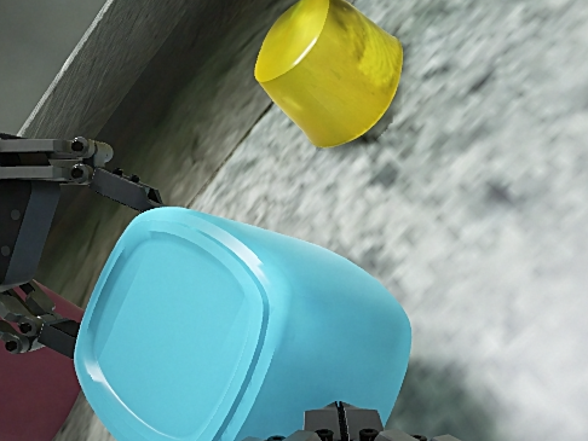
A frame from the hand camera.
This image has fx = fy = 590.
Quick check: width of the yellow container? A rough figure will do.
0.11 m.
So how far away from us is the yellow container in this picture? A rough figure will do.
0.42 m.
